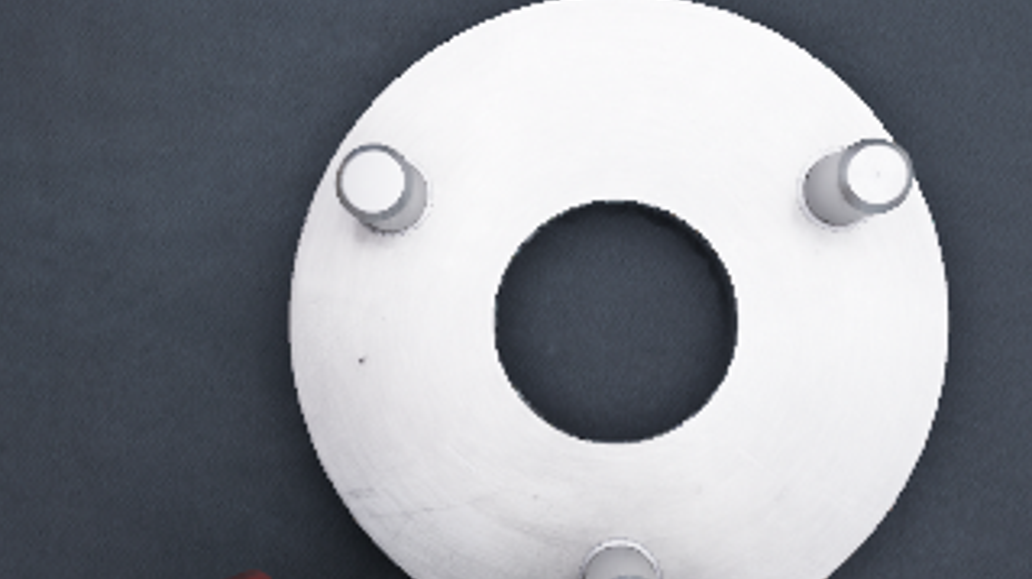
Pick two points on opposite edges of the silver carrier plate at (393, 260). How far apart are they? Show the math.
Actual size ≈ 13.7 cm
Opposite edges: (287, 321), (947, 321)
Size in the image = 947 − 287 = 660 px
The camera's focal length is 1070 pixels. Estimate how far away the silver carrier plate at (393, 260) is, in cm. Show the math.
Depth = focal length × actual size / size in the image = 1070 × 13.7 / 660 = 22.2 cm
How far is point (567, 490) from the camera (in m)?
0.22
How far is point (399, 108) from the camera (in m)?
0.22
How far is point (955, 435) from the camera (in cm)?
22.8
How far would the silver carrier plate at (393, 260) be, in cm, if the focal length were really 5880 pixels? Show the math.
Depth = focal length × actual size / size in the image = 5880 × 13.7 / 660 = 122.1 cm
